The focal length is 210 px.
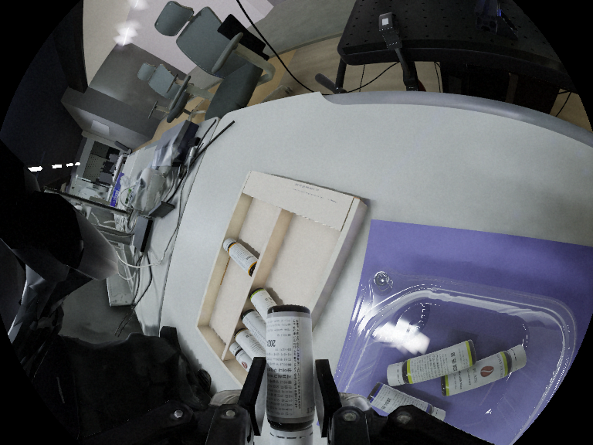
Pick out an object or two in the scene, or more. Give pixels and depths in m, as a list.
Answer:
- charger (161, 212): 0.530 m
- white-labeled bottle (282, 350): 0.085 m

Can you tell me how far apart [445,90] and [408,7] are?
16.96 inches

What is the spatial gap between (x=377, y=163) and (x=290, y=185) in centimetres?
10.4

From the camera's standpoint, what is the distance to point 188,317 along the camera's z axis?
1.234ft

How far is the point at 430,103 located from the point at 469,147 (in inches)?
2.85

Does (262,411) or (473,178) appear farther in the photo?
(473,178)

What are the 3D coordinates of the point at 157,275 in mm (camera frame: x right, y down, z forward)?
(-412, 156, 525)

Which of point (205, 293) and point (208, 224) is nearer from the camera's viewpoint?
point (205, 293)

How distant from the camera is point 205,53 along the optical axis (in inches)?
42.98

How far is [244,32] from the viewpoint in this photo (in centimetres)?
89.2

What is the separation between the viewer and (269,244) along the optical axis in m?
0.25

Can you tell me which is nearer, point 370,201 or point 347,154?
point 370,201

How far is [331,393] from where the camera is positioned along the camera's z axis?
65 mm

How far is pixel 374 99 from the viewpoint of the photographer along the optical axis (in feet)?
0.78

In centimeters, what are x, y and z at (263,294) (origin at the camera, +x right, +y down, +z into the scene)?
(-4.0, 8.7, 24.7)

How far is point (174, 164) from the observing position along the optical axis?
24.52 inches

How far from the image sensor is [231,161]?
393 mm

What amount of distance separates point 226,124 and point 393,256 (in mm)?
455
